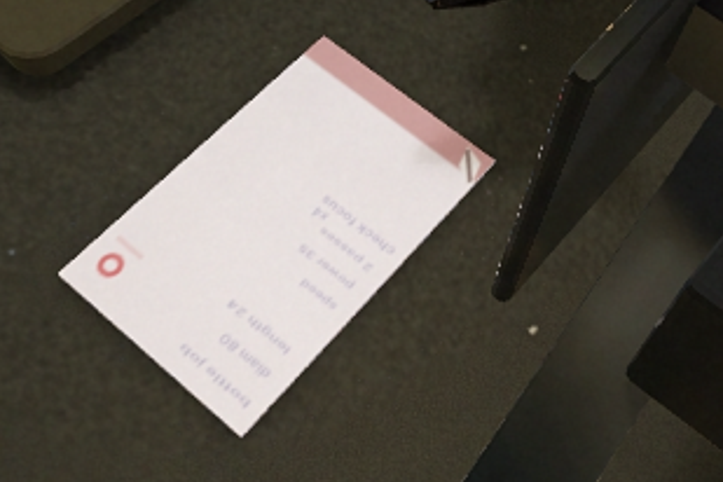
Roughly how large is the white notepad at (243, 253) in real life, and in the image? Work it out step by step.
Physical size ≈ 13.8 cm
Edge pixels: (149, 356), (395, 89)
Size in pixels = √((395 − 149)² + (356 − 89)²) = 363 px
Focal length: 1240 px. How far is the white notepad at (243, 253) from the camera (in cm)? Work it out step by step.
Depth = focal length × physical size / size in pixels = 1240 × 13.8 / 363 = 47.1 cm
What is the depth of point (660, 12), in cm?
20.1
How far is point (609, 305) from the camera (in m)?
0.235
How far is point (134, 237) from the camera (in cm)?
43.6
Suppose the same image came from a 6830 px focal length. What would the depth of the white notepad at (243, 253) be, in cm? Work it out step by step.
Depth = focal length × physical size / size in pixels = 6830 × 13.8 / 363 = 259.7 cm
